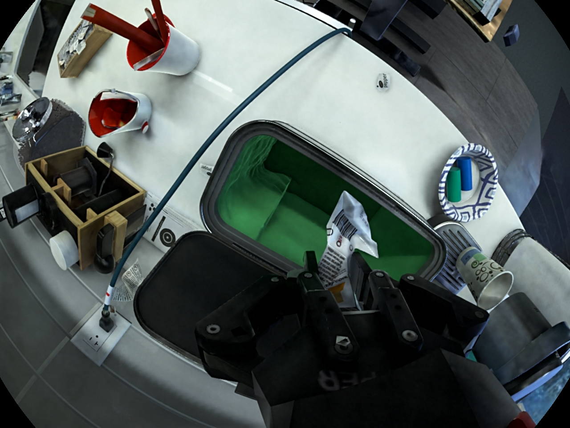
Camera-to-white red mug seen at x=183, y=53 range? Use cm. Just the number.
27.6
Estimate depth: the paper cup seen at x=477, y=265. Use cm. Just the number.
30.0
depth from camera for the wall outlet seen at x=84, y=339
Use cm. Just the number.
23.3
